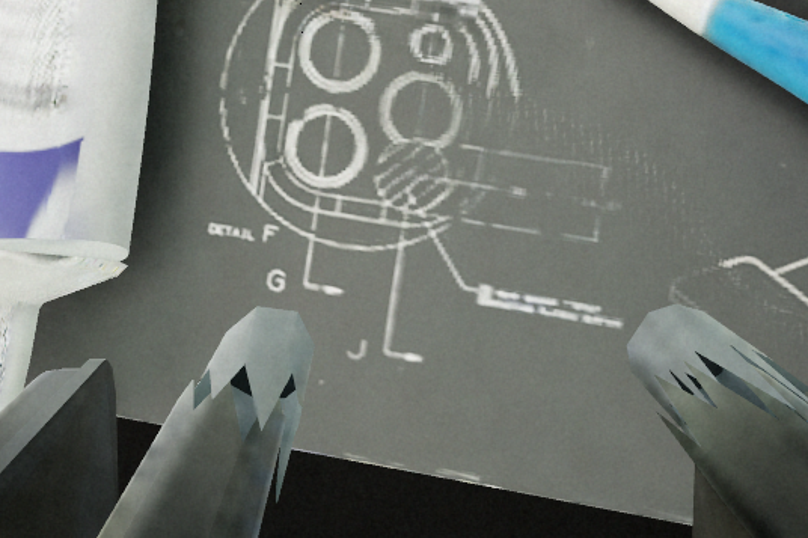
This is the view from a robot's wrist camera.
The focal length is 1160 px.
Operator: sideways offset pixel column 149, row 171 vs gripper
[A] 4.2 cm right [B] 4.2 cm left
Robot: B
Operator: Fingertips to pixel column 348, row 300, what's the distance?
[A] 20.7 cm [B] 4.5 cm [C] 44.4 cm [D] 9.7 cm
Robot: D
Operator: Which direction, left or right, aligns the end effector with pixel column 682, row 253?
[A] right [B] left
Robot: A
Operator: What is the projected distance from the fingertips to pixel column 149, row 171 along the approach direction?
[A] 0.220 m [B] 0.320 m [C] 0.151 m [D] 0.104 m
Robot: D
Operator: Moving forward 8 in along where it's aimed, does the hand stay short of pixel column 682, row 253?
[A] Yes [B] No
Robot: B
